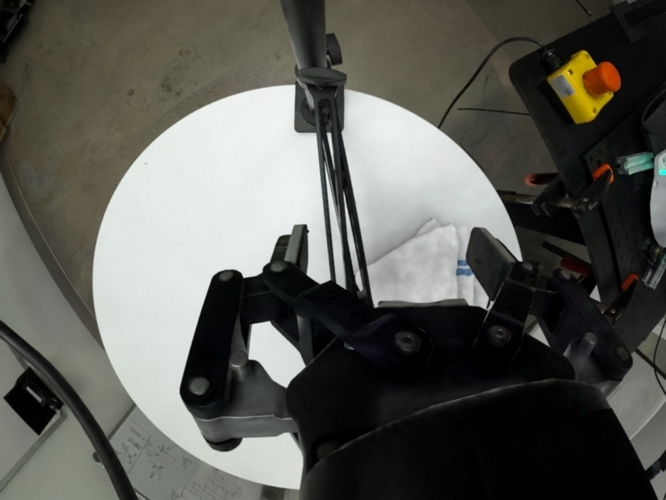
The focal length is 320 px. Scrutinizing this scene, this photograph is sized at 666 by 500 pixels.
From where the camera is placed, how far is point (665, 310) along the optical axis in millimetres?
404

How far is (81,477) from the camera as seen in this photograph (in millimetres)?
720

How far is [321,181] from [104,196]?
1411mm

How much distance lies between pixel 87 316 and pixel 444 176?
1716 millimetres

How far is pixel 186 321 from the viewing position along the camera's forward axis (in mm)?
542

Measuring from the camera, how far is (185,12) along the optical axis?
1.003 metres

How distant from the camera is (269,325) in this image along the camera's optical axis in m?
0.543

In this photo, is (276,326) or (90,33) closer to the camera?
(276,326)

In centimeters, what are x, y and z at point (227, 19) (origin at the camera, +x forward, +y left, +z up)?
(102.2, 43.5, 95.5)

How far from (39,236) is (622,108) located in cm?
224.0

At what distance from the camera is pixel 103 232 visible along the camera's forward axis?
1.652 feet

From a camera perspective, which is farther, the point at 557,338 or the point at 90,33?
the point at 90,33

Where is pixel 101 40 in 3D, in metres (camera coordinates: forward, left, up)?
(1.005, 1.126, 1.019)

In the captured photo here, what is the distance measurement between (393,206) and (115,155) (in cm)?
129.6

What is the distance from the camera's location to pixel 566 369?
0.227 feet

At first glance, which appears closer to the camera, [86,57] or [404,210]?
[404,210]

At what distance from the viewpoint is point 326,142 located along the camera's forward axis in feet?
0.884
